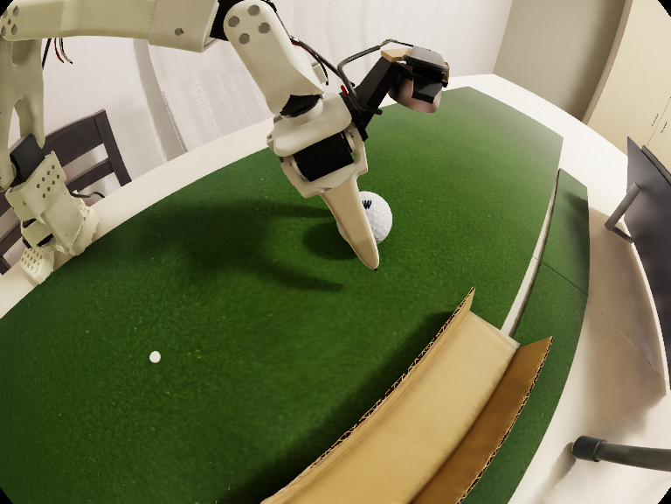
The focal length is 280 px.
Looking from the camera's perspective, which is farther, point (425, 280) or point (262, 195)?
point (262, 195)

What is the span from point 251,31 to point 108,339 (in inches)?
8.33

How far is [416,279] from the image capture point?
0.684 ft

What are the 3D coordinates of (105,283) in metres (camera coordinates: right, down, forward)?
(-0.191, 0.026, 0.178)

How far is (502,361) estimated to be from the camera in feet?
0.541

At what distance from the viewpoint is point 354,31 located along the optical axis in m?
0.748

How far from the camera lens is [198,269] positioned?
198mm

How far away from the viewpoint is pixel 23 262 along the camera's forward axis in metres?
0.162

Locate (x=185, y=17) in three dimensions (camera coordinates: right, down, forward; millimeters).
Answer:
(-64, -100, 78)

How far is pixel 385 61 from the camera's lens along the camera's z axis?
13.2 cm

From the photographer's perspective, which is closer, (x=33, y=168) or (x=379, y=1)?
(x=33, y=168)

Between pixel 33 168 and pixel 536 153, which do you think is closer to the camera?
pixel 33 168

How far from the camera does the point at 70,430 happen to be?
0.333ft

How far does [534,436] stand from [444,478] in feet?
0.260

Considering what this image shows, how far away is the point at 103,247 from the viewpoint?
0.201 meters

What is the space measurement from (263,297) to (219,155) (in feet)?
0.704

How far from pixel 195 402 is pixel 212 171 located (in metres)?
0.243
